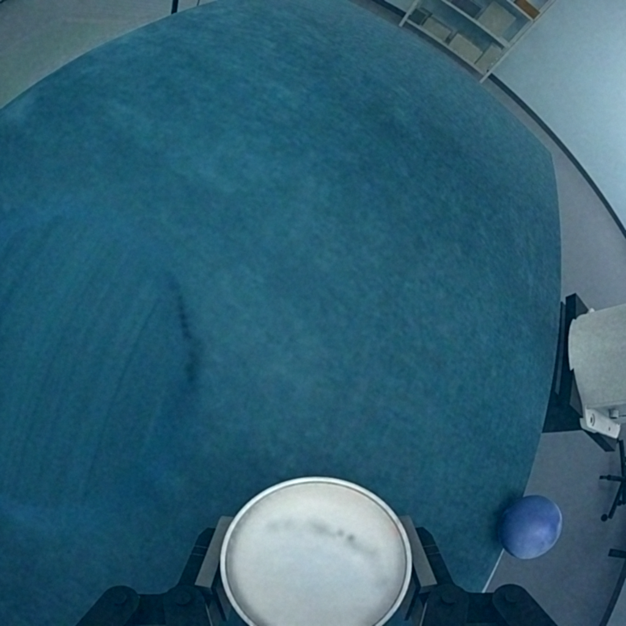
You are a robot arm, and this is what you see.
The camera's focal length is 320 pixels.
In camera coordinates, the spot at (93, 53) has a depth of 231 millimeters.
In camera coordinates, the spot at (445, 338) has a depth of 264 millimeters.
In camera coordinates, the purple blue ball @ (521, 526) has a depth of 191 millimeters.
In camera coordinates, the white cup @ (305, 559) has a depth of 71 millimeters.
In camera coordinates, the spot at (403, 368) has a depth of 241 millimeters.
